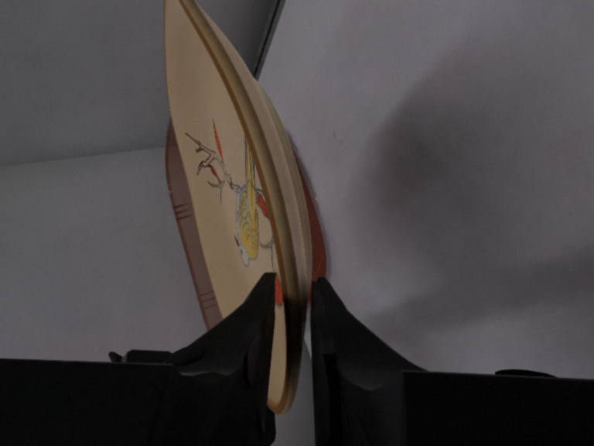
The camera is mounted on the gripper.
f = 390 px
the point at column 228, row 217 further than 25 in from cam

No

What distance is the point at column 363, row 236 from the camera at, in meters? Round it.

Approximately 0.51 m

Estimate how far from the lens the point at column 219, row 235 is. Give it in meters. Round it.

Approximately 0.28 m

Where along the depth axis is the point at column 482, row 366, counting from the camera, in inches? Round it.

Approximately 15 in

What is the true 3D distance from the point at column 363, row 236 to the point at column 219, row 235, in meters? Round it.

Approximately 0.27 m

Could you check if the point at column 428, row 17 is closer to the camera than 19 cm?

No

